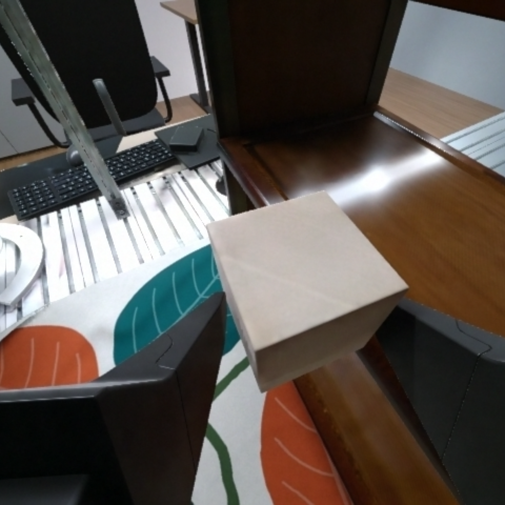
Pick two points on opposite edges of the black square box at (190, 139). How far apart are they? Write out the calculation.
Real span ≈ 8.0 cm
Edges: (171, 138), (201, 140)
Span in the image = sqrt((201 - 171)^2 + (140 - 138)^2) = 30 px
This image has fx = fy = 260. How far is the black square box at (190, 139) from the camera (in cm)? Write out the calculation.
Depth = focal length * real span / span in the image = 260 * 8.0 / 30 = 69.3 cm
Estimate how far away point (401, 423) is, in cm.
32.4
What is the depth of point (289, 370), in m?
0.094
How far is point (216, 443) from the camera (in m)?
0.325
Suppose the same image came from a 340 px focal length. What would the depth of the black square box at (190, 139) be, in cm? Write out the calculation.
Depth = focal length * real span / span in the image = 340 * 8.0 / 30 = 90.7 cm
